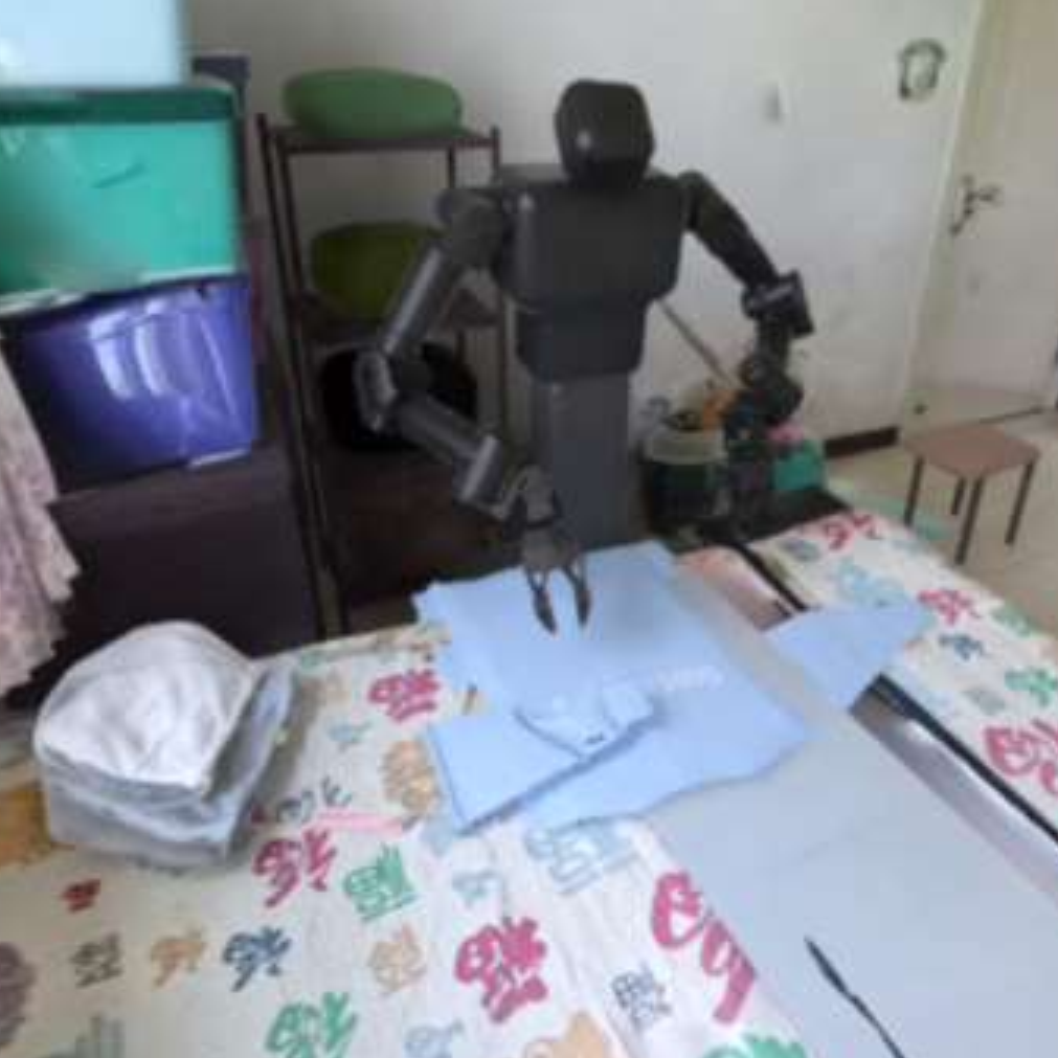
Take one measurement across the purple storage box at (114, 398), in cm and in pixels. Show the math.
Physical span ≈ 30.1 cm
Opposite edges: (99, 292), (127, 482)
Span in the image = √((127 − 99)² + (482 − 292)²) = 192 px
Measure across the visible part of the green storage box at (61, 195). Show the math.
Physical span ≈ 27.6 cm
Opposite edges: (57, 88), (65, 294)
Span in the image = √((65 − 57)² + (294 − 88)²) = 206 px
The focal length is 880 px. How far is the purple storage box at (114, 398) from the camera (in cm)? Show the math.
Distance = focal length × physical span ÷ span in the image = 880 × 30.1 ÷ 192 = 138.0 cm
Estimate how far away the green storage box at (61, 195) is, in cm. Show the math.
Distance = focal length × physical span ÷ span in the image = 880 × 27.6 ÷ 206 = 117.9 cm
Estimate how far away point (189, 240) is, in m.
1.314
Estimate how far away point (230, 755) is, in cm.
124.8
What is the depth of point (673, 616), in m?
1.629
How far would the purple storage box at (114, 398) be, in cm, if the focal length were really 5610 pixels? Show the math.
Distance = focal length × physical span ÷ span in the image = 5610 × 30.1 ÷ 192 = 879.5 cm
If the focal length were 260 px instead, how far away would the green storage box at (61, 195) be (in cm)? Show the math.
Distance = focal length × physical span ÷ span in the image = 260 × 27.6 ÷ 206 = 34.8 cm
